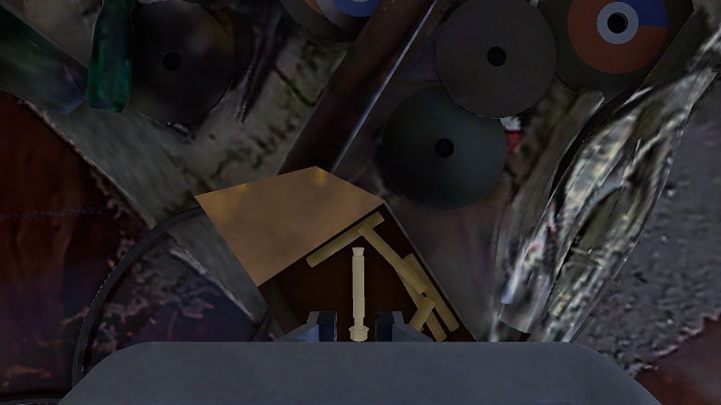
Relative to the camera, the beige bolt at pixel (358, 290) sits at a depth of 25 cm.
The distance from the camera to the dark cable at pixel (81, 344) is 27 cm.
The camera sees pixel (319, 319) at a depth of 19 cm.
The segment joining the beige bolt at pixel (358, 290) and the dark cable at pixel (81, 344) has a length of 21 cm.
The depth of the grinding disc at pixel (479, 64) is 26 cm.
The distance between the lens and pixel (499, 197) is 27 cm.
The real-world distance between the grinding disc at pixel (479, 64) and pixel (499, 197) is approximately 10 cm.
